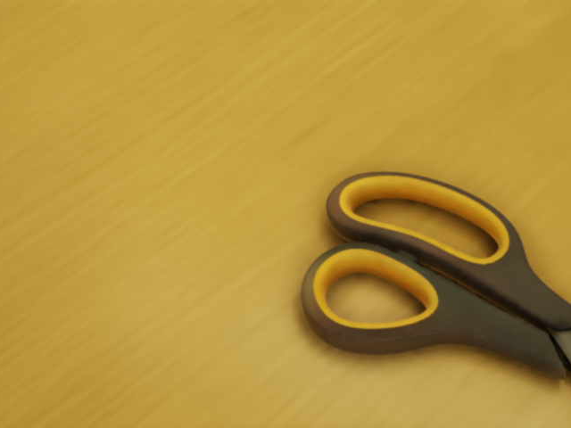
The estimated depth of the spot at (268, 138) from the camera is 39.4 centimeters.
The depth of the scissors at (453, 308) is 32.0 centimeters.
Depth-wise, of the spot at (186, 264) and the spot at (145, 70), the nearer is the spot at (186, 264).
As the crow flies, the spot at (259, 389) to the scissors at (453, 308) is 6.9 centimeters.
